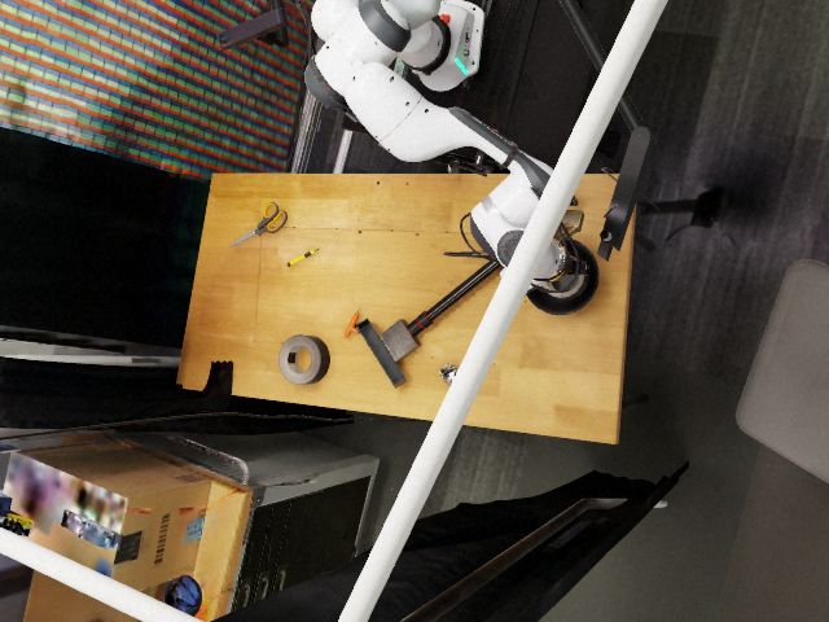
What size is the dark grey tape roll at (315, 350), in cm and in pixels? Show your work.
Physical span ~ 13.5 cm
Edge pixels: (278, 359), (330, 359)
Span in pixels = 330 - 278 = 52 px
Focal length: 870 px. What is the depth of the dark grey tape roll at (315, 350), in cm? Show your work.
Depth = focal length * physical span / span in pixels = 870 * 13.5 / 52 = 225.9 cm
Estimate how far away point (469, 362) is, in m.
0.837
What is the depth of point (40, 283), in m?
2.182
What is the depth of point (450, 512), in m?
1.743
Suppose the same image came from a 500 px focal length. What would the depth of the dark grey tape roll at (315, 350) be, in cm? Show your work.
Depth = focal length * physical span / span in pixels = 500 * 13.5 / 52 = 129.8 cm
